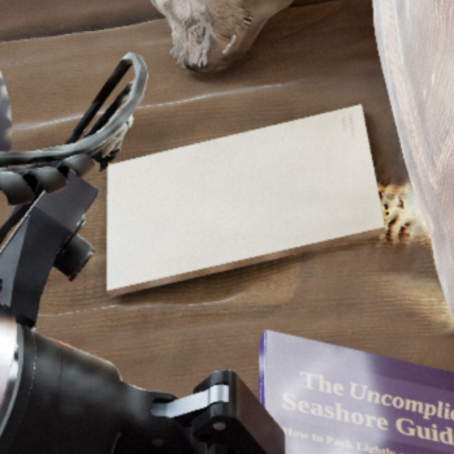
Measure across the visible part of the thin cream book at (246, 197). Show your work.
Actual span ≈ 18.6 cm
Edge pixels: (106, 230), (373, 169)
Span in pixels = √((373 - 106)² + (230 - 169)²) = 274 px
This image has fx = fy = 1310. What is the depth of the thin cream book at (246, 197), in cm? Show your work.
Distance = focal length × actual span / span in pixels = 1310 × 18.6 / 274 = 88.9 cm
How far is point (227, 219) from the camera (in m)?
0.880
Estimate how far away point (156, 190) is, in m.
0.914
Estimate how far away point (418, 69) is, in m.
0.694
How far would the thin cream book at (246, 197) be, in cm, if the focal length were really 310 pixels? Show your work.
Distance = focal length × actual span / span in pixels = 310 × 18.6 / 274 = 21.0 cm
